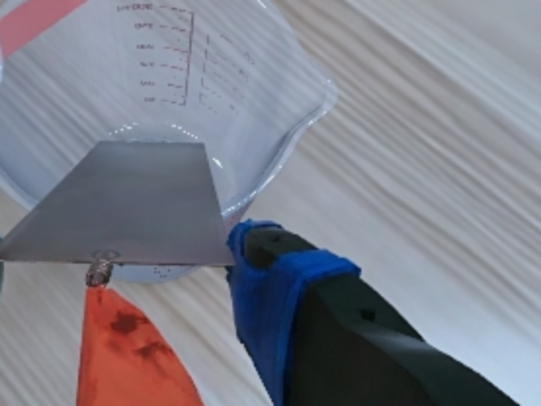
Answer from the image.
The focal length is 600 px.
Input: Camera-to-pixel (397, 41) range, in cm? No need to be exact.
Output: 29 cm
Input: what depth is the clear empty measuring cup at (141, 34) at
Report lengths in cm. No need to be exact.
Output: 21 cm
Input: camera to pixel (116, 143) distance pls
Report lengths in cm. No need to be exact.
Output: 24 cm
